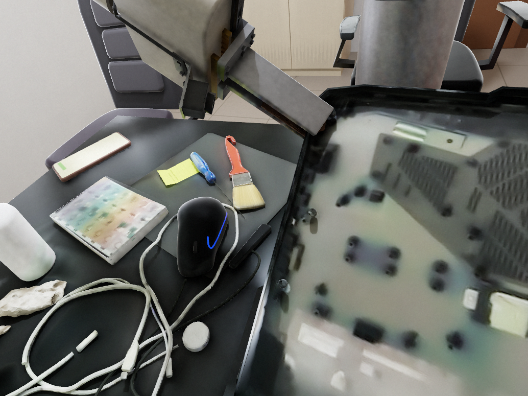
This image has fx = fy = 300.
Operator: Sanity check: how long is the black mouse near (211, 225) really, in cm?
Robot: 10.2 cm
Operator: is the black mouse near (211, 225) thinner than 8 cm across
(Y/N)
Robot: Y
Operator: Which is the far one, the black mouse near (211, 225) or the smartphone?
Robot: The smartphone
